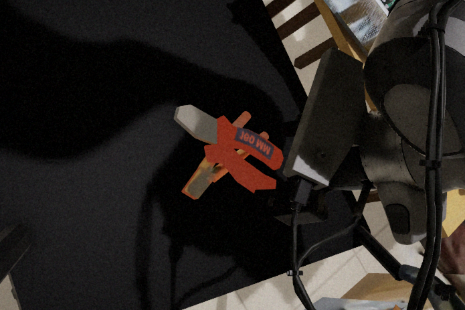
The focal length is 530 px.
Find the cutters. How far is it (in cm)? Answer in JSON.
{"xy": [198, 189], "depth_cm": 62.3}
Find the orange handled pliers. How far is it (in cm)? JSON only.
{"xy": [220, 127], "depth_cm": 64.4}
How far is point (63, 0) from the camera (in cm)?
62.0
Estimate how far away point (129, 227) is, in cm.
58.7
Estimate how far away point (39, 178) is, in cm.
55.8
